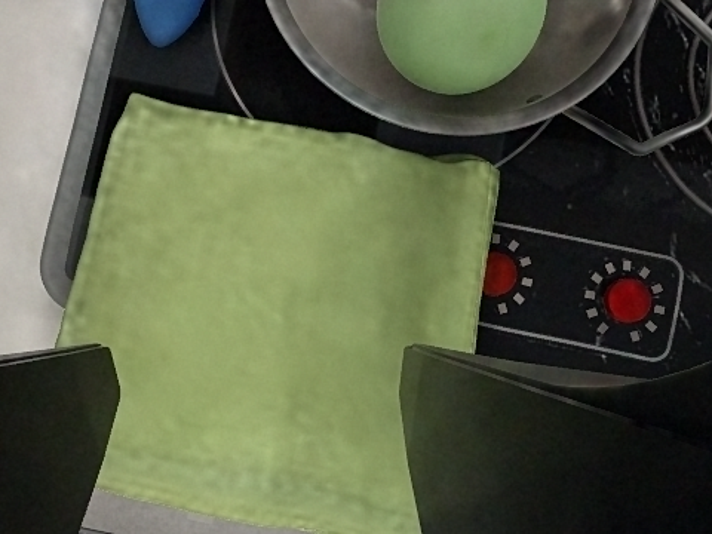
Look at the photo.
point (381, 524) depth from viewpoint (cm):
18.2
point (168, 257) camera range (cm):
18.3
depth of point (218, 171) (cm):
18.6
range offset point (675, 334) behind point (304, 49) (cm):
3.2
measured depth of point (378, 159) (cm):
18.9
